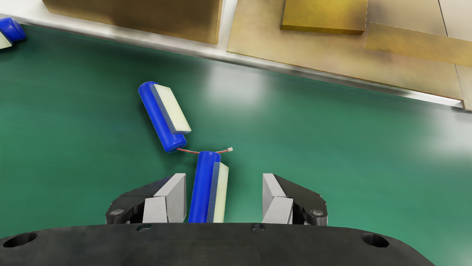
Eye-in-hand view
> Need the left-right offset of the cardboard mat seen at column 353, row 57 wrt the fingertips. In metres, please. Positive means right.
+0.144
> What left-right and up-down translation of the end effector aligns it with point column 409, row 136, leaving depth alone? In metres, please. Count right and down as positive.
[+0.200, -0.024]
> Along the approach axis only, how far from the fingertips to the cardboard mat seen at column 353, row 57? In metres, please.
0.123
> Which way is point column 50, row 115 from the gripper, left or right?
left
> Point column 50, row 115: how far in front of the fingers, along the direction the hand points? In metres, please.
0.058
> Which side would I find point column 332, row 187 on relative to my fingers, left or right?
right
